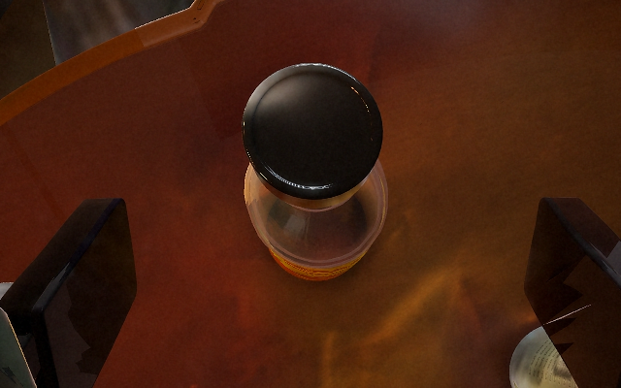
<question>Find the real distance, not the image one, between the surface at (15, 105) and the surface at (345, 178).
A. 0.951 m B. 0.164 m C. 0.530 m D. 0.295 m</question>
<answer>D.</answer>
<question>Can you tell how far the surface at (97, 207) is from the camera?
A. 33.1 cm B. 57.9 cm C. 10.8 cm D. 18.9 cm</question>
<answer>C.</answer>
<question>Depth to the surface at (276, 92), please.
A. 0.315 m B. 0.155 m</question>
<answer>B.</answer>
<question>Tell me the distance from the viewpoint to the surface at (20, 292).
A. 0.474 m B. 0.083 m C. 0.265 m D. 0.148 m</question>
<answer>B.</answer>
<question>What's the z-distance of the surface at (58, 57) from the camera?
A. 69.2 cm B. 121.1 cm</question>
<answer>A.</answer>
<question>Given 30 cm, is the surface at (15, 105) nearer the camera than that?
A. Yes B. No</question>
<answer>B.</answer>
